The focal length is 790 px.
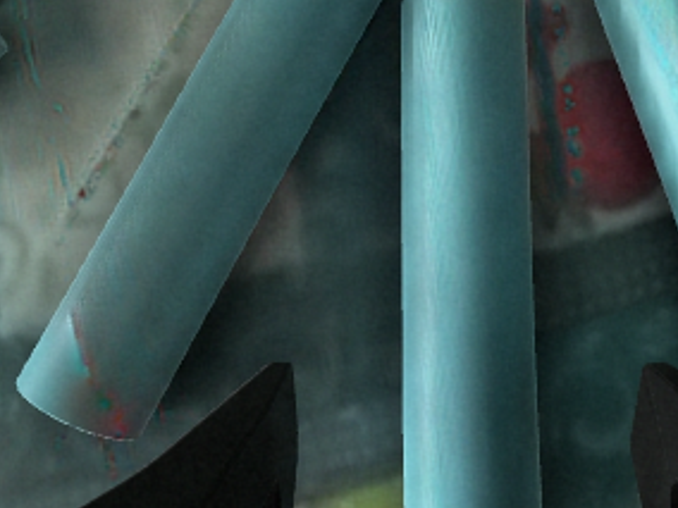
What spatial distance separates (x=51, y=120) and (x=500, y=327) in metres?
0.089

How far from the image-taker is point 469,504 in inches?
4.52

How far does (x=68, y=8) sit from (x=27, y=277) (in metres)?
0.050

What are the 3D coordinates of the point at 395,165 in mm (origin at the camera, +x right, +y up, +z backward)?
(10, 16, -142)

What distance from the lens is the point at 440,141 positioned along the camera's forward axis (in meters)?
0.121

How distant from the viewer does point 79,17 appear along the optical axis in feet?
0.489

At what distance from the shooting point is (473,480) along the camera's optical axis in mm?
115

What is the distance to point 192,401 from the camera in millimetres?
141

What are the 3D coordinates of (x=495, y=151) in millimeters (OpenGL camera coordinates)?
(24, 16, -120)

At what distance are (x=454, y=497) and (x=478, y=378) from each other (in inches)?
0.68

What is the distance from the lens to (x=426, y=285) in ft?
0.396

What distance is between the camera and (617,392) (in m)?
0.135

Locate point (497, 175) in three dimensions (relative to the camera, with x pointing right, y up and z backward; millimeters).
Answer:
(24, 12, -119)

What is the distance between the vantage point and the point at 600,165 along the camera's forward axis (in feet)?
0.455

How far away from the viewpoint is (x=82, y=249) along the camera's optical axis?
14.5cm

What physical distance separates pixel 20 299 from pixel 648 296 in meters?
0.111
